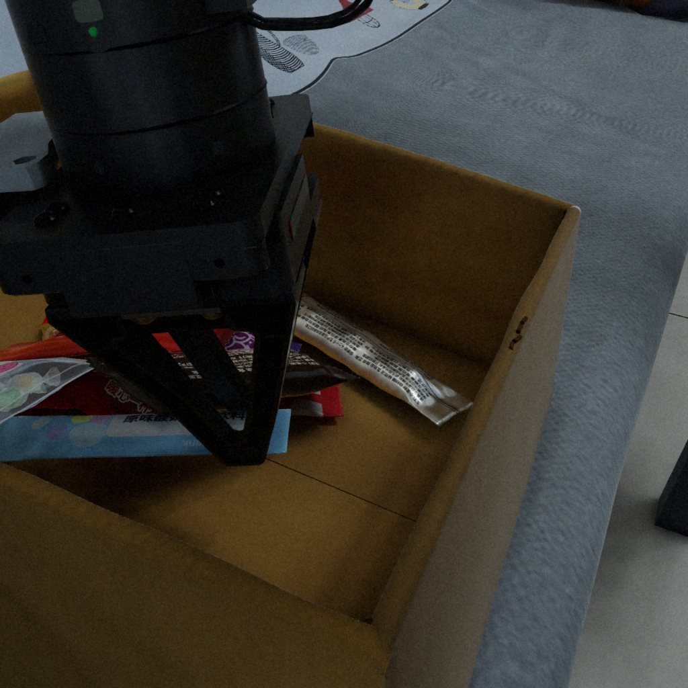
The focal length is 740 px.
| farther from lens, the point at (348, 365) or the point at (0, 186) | The point at (348, 365). |
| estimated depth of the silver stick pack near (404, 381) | 0.37 meters. |
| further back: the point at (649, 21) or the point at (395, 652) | The point at (649, 21). |
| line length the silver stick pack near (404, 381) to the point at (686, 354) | 0.80 meters. |
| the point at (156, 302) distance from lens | 0.17 meters. |
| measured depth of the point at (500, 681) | 0.29 meters. |
